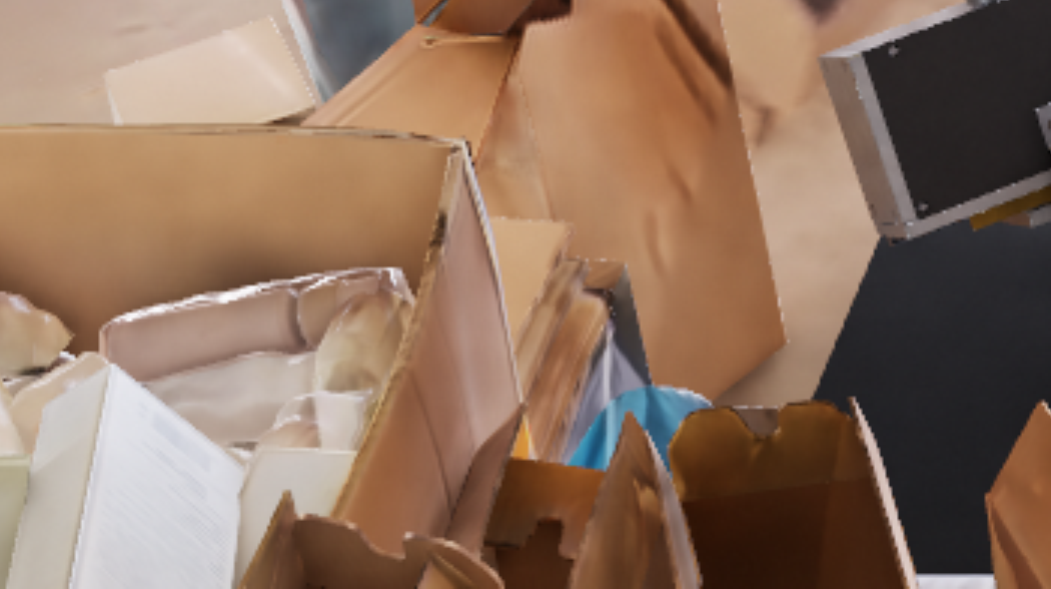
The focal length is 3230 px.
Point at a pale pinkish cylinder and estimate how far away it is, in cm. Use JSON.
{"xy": [169, 356], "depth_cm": 156.5}
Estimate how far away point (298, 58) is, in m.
3.137
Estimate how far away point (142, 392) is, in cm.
133.0
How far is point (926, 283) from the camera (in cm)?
216.6
